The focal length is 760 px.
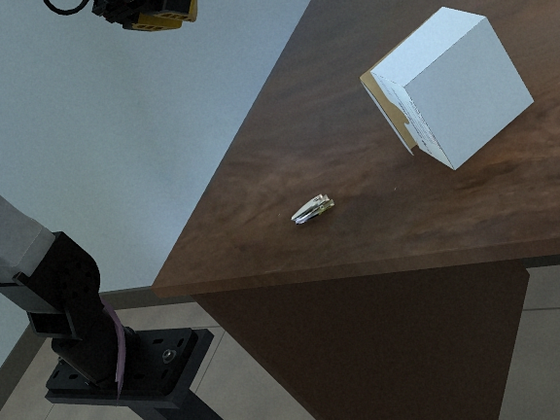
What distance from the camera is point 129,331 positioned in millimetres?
767

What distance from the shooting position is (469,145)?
0.669m

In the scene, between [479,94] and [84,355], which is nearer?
[479,94]

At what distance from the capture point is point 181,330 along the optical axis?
72.8 cm

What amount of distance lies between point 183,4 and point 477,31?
0.337m

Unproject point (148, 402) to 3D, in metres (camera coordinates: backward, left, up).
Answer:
(-0.700, 0.123, -0.179)

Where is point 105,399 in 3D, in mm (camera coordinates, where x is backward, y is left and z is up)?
(-740, 172, -187)

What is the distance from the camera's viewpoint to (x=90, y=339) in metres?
0.711

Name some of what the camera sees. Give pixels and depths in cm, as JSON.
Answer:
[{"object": "white box", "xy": [472, 101], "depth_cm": 65.4}, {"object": "small nail clipper", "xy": [305, 216], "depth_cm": 75.1}]

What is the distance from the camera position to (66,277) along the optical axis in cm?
68.5

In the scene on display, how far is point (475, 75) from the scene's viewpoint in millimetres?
646

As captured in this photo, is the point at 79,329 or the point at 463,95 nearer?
the point at 463,95

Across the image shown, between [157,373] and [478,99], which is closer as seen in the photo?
[478,99]

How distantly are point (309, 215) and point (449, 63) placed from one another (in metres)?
0.210

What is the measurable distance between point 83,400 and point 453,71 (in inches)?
19.02

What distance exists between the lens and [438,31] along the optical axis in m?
0.657

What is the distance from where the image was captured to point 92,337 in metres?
0.712
